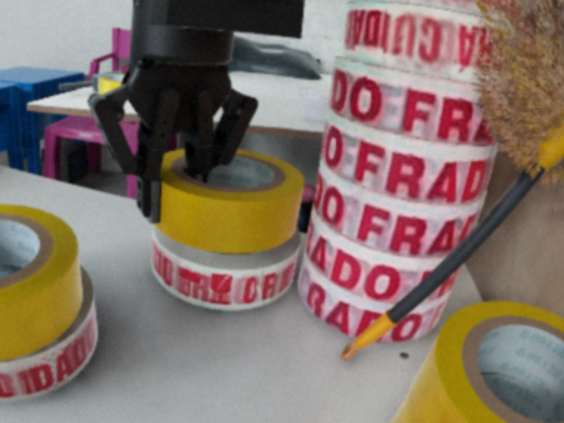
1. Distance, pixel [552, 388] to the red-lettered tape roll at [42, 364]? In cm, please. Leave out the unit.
31.5
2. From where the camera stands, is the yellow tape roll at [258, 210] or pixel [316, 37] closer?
yellow tape roll at [258, 210]
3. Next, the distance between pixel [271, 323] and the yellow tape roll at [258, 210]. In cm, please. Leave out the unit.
10.5
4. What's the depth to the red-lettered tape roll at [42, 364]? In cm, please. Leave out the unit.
19.9
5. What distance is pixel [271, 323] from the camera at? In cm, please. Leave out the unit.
32.7
